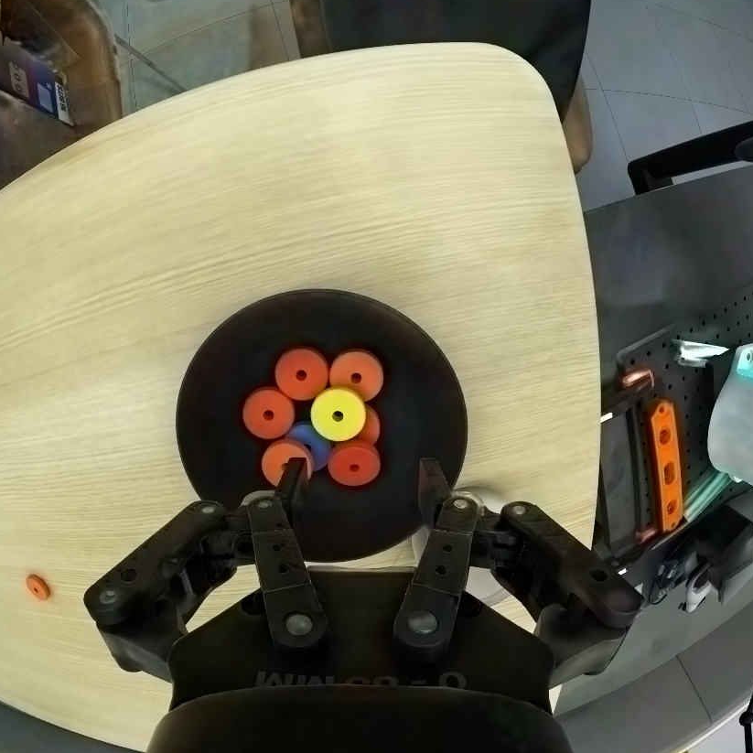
How broad is the yellow disc at 325,403?
[A] 1.4 inches
[B] 0.9 inches
Answer: A
